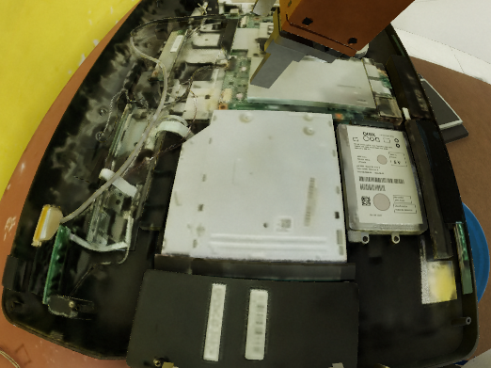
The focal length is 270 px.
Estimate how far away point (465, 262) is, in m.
0.16
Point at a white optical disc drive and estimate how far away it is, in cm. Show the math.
Position in the image: (243, 178)
Edge pixels: (172, 192), (342, 197)
Apparent size = sqrt((342 - 172)^2 + (197 - 192)^2) = 170 px
Real size: about 12.8 cm
Distance = focal length * real size / apparent size = 270 * 12.8 / 170 = 20.3 cm
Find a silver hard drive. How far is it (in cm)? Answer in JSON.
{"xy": [389, 188], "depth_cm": 20.5}
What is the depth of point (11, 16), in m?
0.19
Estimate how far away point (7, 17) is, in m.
0.18
